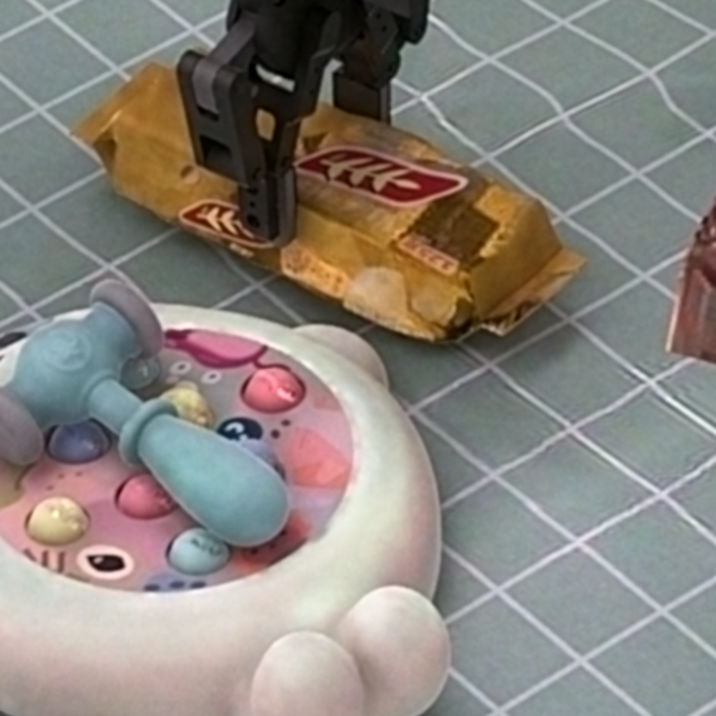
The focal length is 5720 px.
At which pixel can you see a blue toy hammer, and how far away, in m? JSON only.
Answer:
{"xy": [14, 413], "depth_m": 2.041}

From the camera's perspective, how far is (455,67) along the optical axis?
230.5 centimetres

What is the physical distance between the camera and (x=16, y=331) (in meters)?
2.146

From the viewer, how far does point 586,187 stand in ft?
7.367

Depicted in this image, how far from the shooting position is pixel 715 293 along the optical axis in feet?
6.311

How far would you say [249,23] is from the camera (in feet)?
6.933

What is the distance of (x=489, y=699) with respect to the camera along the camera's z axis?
2035 millimetres

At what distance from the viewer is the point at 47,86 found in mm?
2304

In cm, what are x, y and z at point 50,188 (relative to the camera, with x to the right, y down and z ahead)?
(-12.1, -6.7, 225.6)

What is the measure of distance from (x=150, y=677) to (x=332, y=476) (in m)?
0.107

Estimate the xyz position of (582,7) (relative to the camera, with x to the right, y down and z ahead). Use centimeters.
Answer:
(9.1, -14.3, 233.1)

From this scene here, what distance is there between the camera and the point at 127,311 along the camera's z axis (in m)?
2.064

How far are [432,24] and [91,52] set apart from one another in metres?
0.139

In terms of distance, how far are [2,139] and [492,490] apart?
28.6 centimetres
